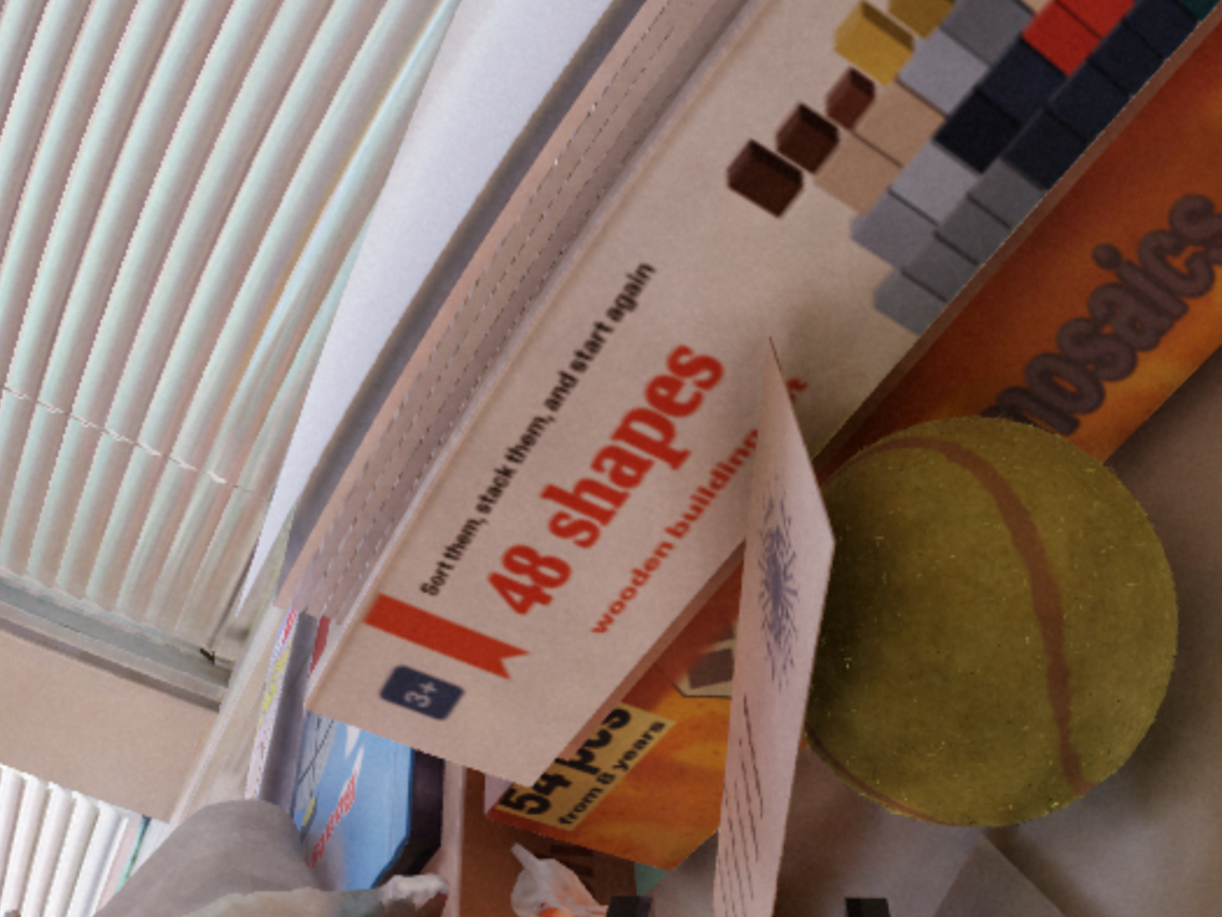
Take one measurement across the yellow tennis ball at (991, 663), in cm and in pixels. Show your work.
Real span: about 5.8 cm
Edges: (981, 825), (1008, 420)
Apparent span = sqrt((1008 - 981)^2 + (825 - 420)^2) = 406 px
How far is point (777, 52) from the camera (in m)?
0.14
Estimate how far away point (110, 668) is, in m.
0.61
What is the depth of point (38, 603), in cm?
58.5
